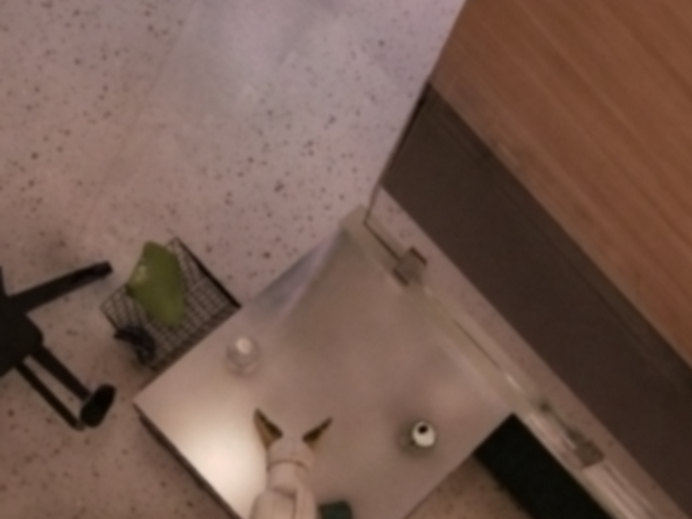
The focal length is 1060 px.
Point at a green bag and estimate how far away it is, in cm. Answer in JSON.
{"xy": [156, 299], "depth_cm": 313.7}
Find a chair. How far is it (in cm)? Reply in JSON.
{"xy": [24, 342], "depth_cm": 259.0}
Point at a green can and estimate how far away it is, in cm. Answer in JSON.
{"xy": [423, 432], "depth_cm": 241.6}
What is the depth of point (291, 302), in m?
2.411
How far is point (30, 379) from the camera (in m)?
2.645
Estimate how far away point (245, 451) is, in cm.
232.4
